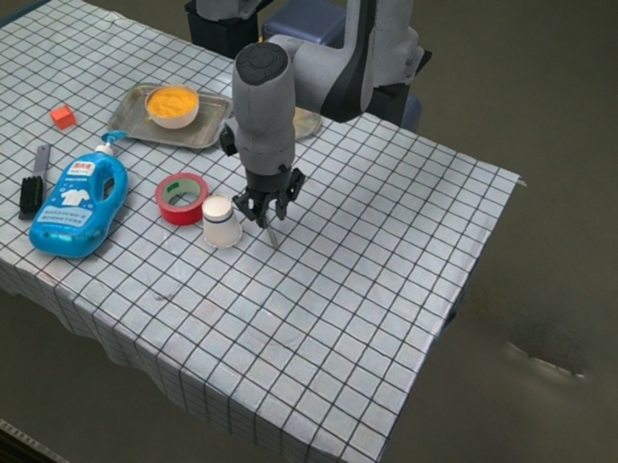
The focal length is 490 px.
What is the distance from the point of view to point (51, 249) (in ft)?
2.834

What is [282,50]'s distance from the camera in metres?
0.643

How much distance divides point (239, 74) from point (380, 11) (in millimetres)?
563

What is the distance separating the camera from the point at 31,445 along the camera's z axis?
765 mm

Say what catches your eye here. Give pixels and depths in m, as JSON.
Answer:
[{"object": "blue pump bottle", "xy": [72, 235], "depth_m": 0.849}, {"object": "brush", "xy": [27, 208], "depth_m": 0.925}, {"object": "white paper cup", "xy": [223, 227], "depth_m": 0.875}, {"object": "orange cube", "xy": [59, 115], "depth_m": 1.074}, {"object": "red tape roll", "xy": [174, 187], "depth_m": 0.970}]

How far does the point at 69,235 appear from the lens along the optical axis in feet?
2.783

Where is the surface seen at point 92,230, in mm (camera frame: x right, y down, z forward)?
(-379, -2, 864)

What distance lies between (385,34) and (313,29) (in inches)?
10.73

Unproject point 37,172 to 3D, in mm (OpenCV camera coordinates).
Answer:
(-552, -120, 1000)

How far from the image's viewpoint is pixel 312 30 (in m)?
1.298

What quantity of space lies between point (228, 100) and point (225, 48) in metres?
0.338

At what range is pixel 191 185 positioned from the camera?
3.190ft

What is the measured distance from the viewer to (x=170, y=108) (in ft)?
3.554

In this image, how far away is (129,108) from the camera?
1127 mm

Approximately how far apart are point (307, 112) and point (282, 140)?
0.460 meters

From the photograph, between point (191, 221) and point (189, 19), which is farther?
point (189, 19)

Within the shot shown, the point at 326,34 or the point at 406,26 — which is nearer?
the point at 406,26

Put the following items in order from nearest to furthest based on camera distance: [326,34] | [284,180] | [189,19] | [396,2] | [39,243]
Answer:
1. [284,180]
2. [39,243]
3. [396,2]
4. [326,34]
5. [189,19]
